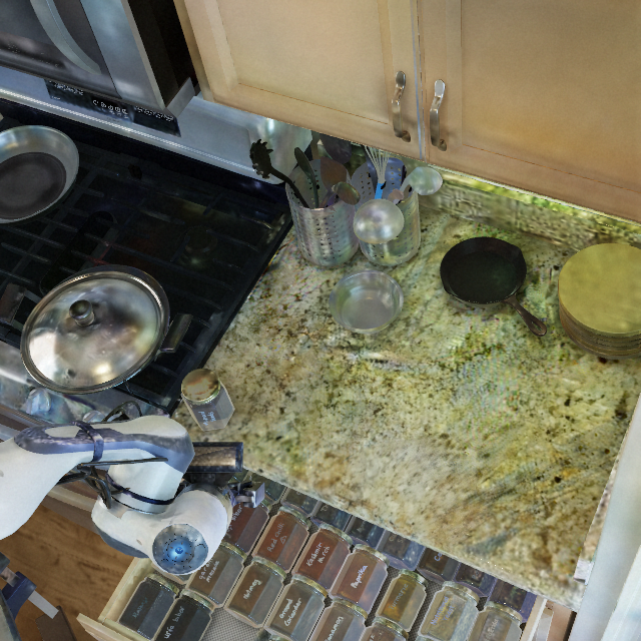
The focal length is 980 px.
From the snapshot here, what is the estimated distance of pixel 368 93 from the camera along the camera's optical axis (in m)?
1.312

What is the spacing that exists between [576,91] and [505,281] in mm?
721

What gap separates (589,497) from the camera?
159.0cm

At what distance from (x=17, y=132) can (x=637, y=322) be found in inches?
52.96

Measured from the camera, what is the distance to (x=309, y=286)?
1.889 m

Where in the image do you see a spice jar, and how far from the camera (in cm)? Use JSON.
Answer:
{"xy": [301, 607], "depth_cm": 163.6}

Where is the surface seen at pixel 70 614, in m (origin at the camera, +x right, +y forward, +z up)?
(-0.651, 2.552, -0.766)

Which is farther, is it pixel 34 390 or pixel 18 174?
pixel 18 174

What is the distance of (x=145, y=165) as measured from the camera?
6.828 feet

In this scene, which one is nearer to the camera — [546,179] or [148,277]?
[546,179]

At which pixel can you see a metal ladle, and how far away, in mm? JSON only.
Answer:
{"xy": [387, 220], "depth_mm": 1657}

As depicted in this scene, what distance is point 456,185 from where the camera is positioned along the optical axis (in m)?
1.861

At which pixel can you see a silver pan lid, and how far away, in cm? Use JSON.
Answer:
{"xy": [90, 341], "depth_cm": 171.0}

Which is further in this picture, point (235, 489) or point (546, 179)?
point (235, 489)

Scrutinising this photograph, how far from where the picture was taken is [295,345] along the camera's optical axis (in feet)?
5.973

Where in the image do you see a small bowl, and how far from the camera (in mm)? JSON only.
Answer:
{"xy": [350, 299], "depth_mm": 1847}

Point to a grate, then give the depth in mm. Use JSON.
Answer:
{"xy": [93, 172], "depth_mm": 2090}

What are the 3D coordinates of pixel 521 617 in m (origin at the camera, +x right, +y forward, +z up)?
(0.328, 1.600, -0.485)

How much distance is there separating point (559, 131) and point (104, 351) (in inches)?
34.77

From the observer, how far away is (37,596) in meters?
1.904

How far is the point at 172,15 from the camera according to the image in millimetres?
1386

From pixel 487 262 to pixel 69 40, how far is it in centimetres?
88.5
